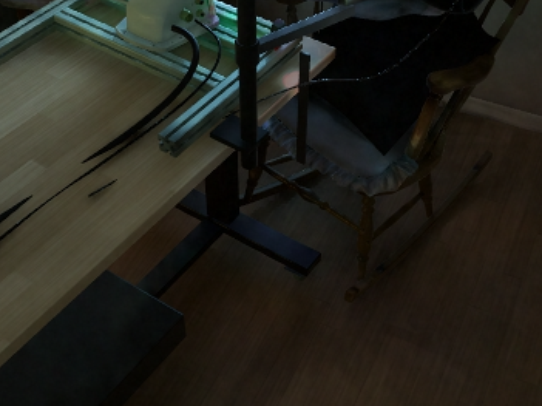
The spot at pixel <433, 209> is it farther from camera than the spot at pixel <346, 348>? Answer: yes
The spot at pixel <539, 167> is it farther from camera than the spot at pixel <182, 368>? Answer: yes
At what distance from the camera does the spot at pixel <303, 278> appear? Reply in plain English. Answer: Approximately 2.26 m.
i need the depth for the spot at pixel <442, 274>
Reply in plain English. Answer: About 2.28 m from the camera.
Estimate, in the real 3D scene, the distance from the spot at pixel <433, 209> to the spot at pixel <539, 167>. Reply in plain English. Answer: Close to 0.41 m.
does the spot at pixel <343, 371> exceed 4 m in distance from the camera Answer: no
